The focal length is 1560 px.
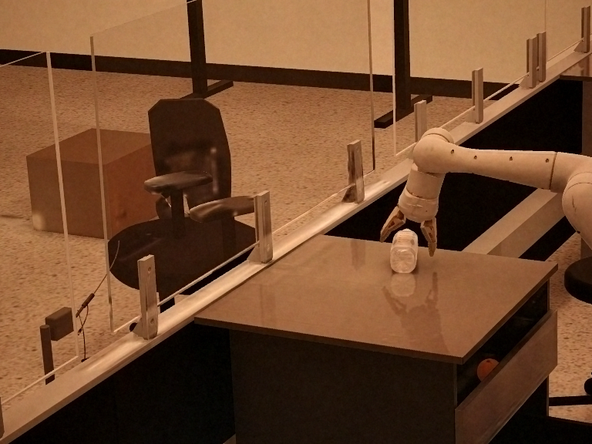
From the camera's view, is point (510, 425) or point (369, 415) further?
point (510, 425)

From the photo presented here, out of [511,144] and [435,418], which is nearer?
[435,418]

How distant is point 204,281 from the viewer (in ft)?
15.909

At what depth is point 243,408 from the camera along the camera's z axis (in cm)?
348.2

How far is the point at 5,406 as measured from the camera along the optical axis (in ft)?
16.753

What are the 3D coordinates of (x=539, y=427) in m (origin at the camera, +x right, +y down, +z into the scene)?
(0.592, 0.499, 3.789)

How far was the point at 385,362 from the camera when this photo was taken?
3.272 meters

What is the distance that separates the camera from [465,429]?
324.7cm

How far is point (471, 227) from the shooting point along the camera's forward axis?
4.987 meters

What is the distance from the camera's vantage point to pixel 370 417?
333.1cm

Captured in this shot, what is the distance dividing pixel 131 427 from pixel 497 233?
2.042 m

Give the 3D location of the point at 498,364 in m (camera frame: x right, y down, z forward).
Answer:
(0.445, 0.314, 3.432)

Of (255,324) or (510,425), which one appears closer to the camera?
(255,324)

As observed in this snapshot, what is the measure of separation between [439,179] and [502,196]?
64.87 inches

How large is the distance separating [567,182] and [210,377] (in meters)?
0.928

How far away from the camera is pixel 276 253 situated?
12.546 ft

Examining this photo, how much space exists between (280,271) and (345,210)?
468mm
